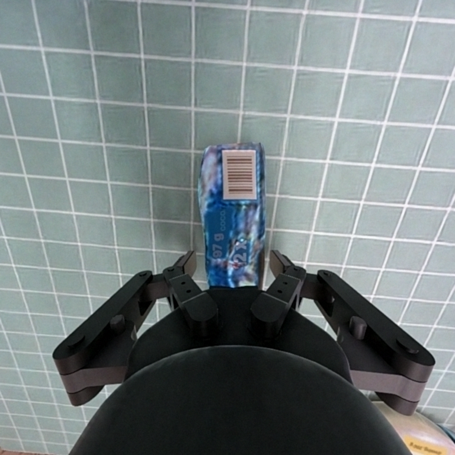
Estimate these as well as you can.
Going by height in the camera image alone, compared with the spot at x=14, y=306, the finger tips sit higher.
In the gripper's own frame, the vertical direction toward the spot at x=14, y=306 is down.
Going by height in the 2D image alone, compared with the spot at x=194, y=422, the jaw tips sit higher.
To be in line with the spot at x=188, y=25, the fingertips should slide 42 mm left.
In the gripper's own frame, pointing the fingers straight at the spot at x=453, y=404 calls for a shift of 351 mm right and 254 mm down.
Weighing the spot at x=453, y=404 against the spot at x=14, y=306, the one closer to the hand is the spot at x=14, y=306.
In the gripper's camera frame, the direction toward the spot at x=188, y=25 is up.
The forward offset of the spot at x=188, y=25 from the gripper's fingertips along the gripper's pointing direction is 15 mm.
